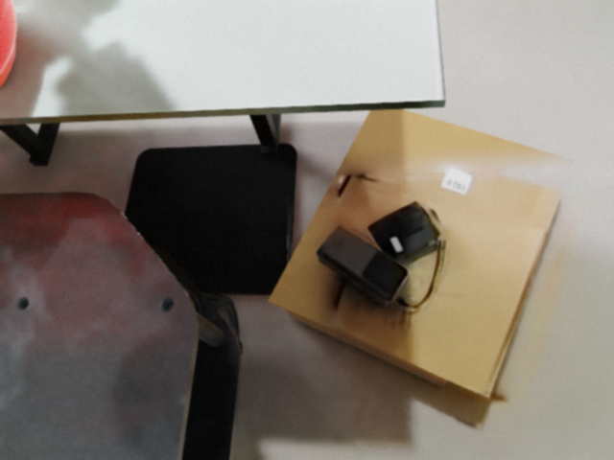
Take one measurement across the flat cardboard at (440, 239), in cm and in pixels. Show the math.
Physical size ≈ 34.2 cm
Edges: (327, 191), (531, 279)
Size in the image = sqrt((531 - 327)^2 + (279 - 191)^2) = 222 px
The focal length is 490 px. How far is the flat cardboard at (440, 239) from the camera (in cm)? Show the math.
Distance = focal length * physical size / size in the image = 490 * 34.2 / 222 = 75.5 cm
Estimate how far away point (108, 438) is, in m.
0.39
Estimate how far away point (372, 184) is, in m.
0.82
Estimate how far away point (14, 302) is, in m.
0.45
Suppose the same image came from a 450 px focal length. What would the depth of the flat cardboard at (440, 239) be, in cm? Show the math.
Distance = focal length * physical size / size in the image = 450 * 34.2 / 222 = 69.3 cm
